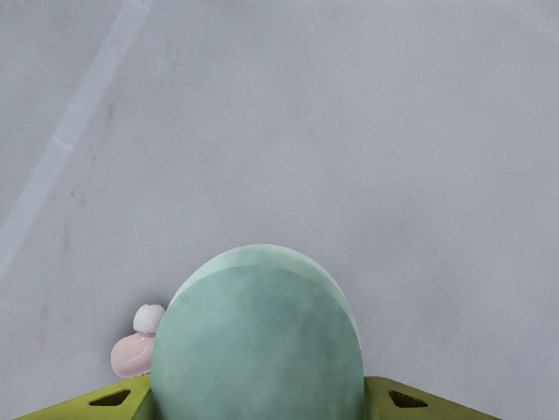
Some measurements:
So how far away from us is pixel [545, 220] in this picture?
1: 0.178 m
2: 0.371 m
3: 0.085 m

1: 0.178 m

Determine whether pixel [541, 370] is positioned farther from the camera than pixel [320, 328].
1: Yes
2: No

1: Yes

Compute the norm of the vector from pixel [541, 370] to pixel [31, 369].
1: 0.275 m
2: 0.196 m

2: 0.196 m

